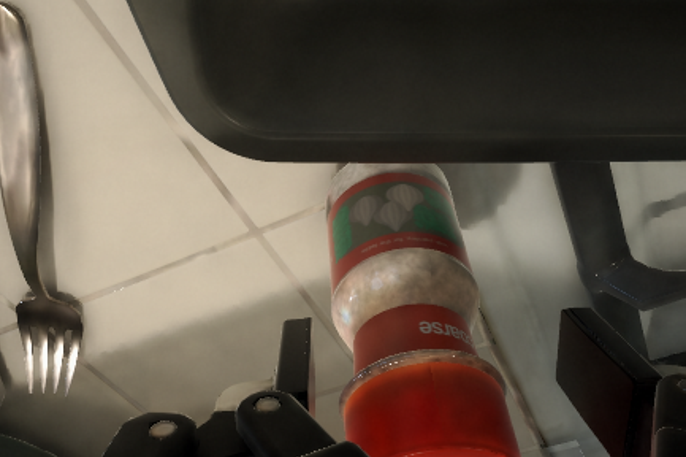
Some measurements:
Q1. Am I, at my fingertips, closer than 4cm to the spot at column 476, row 2? (Y/N)
A1. N

Q2. fingers to the red capped spice jar seen at column 392, row 314 how far
Give it in cm. Number only.
A2. 1.2

